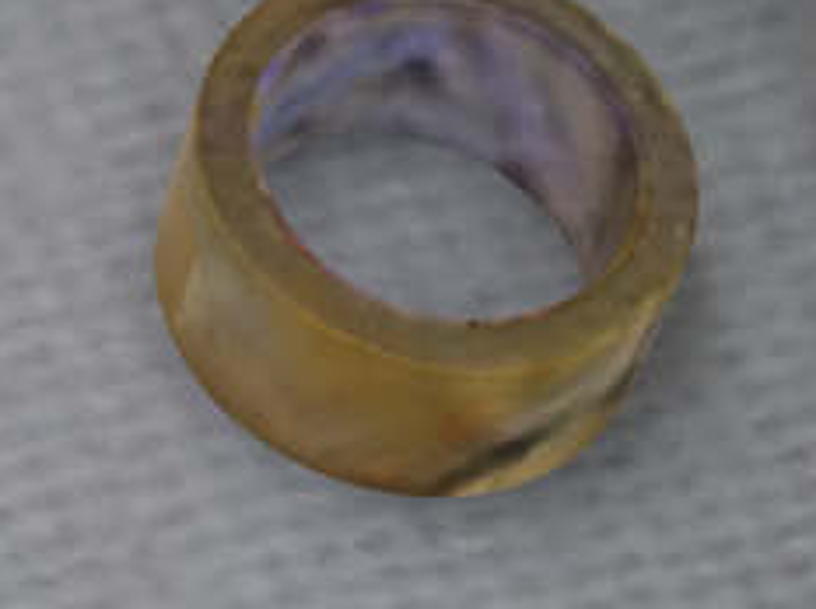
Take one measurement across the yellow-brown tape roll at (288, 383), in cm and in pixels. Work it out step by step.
Real size ≈ 9.9 cm
Edges: (182, 145), (668, 307)
Size in pixels = √((668 − 182)² + (307 − 145)²) = 512 px
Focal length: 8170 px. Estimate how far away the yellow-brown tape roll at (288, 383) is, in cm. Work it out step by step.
Depth = focal length × real size / size in pixels = 8170 × 9.9 / 512 = 158.0 cm
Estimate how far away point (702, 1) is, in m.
1.685
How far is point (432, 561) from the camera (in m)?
1.602
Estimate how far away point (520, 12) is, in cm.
161.9
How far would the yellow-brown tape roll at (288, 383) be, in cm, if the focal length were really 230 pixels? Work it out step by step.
Depth = focal length × real size / size in pixels = 230 × 9.9 / 512 = 4.4 cm
